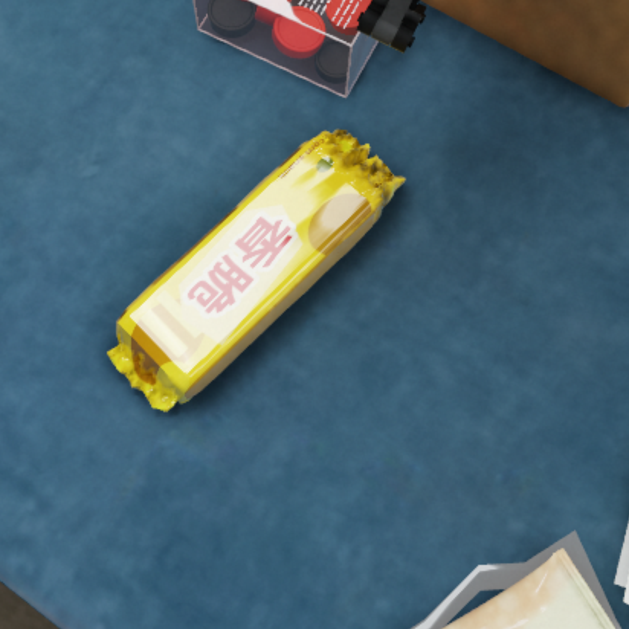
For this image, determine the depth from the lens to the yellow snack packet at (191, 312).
about 0.628 m
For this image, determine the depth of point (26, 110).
about 0.700 m
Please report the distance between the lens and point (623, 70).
about 0.672 m
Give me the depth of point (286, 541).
about 0.639 m
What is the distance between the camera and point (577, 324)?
about 0.674 m
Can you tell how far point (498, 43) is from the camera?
about 0.718 m
